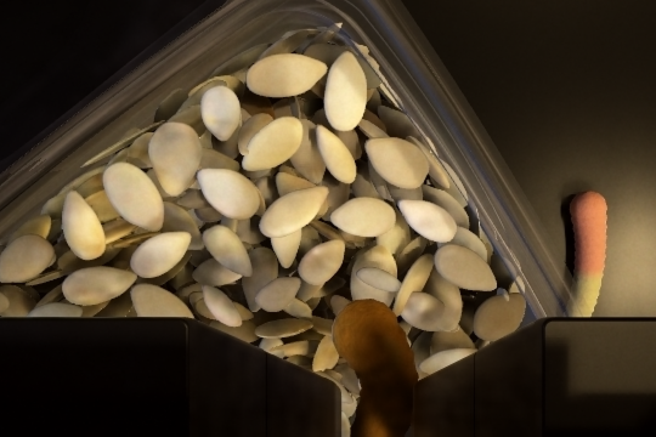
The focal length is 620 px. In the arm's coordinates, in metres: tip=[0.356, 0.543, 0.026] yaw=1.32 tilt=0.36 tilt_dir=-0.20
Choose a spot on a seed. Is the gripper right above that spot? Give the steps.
Seed: at (286, 71)
Where the gripper would land: (379, 286)
Error right in the image ≈ -0.022 m
Error up in the image ≈ 0.056 m
Image right, in the arm's axes = (cos(yaw), sin(yaw)) = (cos(1.32), sin(1.32)) = (0.248, 0.969)
Image up, in the arm's axes = (-sin(yaw), cos(yaw)) = (-0.969, 0.248)
Move = error right · image right + error up · image up = -0.022 · (0.248, 0.969) + 0.056 · (-0.969, 0.248) = (-0.060, -0.007) m
Target = tip + move = (0.356, 0.543) + (-0.060, -0.007) = (0.296, 0.536) m
Length of the move = √((-0.060)² + (-0.007)²) = 0.060 m
Lined up (within 0.02 m)? 0.060 ≥ 0.02, so no
